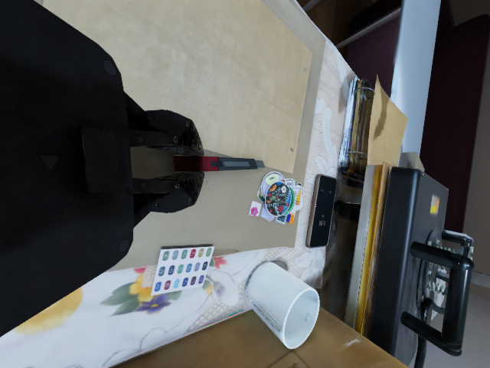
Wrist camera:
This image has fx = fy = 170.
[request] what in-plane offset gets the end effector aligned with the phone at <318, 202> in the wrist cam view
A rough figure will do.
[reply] 18 centimeters right and 8 centimeters down
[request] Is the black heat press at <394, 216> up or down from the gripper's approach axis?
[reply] down
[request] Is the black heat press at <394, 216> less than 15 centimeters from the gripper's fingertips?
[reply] no
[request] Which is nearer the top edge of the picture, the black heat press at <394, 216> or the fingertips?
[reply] the fingertips
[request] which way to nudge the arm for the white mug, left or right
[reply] right
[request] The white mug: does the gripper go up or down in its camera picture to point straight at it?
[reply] down
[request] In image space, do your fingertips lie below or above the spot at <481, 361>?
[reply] above
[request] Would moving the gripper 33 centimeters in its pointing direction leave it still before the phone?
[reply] no
